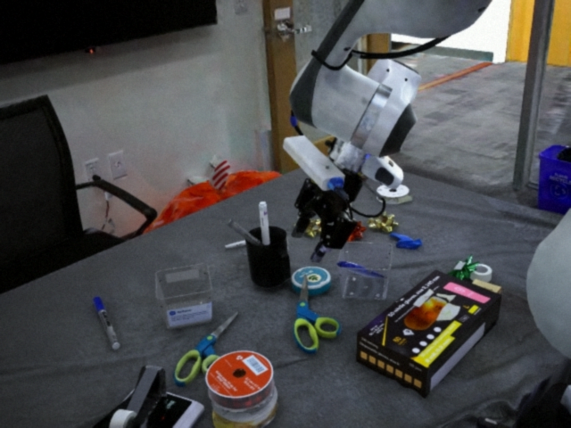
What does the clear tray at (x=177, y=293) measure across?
I'd say 3.8 in.
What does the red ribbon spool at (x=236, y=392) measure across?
I'd say 3.7 in.
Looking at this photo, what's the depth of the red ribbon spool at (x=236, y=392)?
The depth is 32.5 in.
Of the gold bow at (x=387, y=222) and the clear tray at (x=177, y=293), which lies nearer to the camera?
The closer one is the clear tray.
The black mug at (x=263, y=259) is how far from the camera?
Around 44.6 in.
